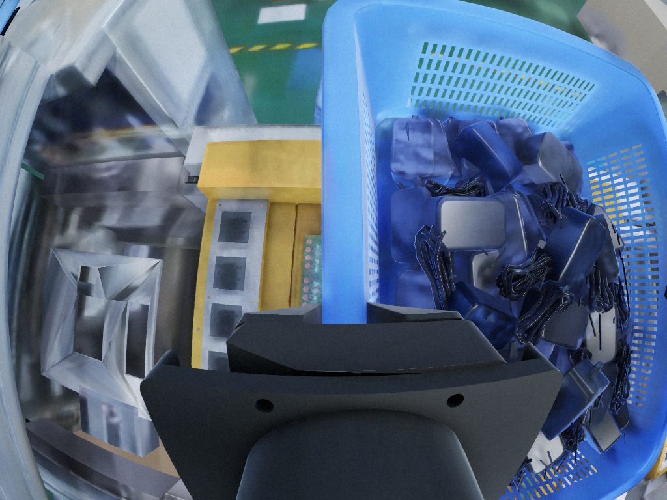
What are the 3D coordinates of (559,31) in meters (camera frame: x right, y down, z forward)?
(0.185, -0.179, 0.160)

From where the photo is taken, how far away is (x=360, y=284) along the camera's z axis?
5.74 inches

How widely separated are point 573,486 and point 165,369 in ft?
1.081

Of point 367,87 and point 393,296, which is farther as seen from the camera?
point 393,296

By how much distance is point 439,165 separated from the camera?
247 mm

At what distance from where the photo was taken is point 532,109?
24.4cm

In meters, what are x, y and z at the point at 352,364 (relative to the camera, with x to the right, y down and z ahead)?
(0.004, 0.027, 0.069)

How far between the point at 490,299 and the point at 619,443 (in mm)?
258

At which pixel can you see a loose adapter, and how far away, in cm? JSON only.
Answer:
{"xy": [477, 230], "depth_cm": 19.7}

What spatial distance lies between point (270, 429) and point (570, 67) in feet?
1.055

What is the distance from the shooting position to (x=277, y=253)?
1.204 ft

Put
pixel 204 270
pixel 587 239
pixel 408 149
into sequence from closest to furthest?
pixel 587 239
pixel 408 149
pixel 204 270

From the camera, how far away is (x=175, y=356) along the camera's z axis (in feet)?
0.221

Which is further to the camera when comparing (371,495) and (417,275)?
(417,275)

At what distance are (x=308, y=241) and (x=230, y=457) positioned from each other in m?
0.306

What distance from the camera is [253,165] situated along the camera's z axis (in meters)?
0.341

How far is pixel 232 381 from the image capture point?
0.191 ft

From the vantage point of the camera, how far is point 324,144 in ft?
0.499

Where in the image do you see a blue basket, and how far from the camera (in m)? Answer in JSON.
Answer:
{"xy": [370, 47], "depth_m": 0.194}
